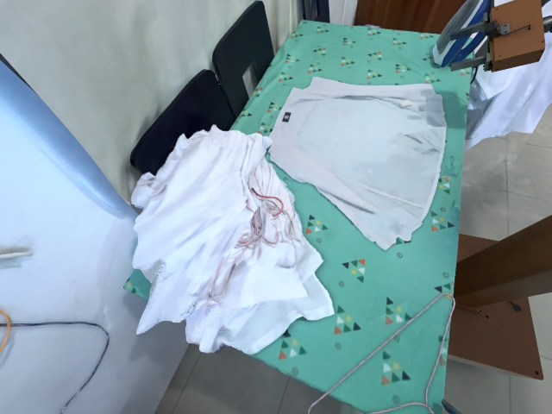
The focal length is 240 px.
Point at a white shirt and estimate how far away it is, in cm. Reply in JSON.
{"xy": [395, 133], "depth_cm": 83.3}
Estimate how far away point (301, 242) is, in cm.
64.8
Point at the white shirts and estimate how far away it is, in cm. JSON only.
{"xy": [210, 206], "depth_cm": 56.1}
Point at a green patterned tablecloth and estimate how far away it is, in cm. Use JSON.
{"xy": [356, 263], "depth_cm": 63.7}
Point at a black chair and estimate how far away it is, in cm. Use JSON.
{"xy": [241, 44], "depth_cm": 89.6}
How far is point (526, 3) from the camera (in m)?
0.585
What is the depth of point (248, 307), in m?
0.524
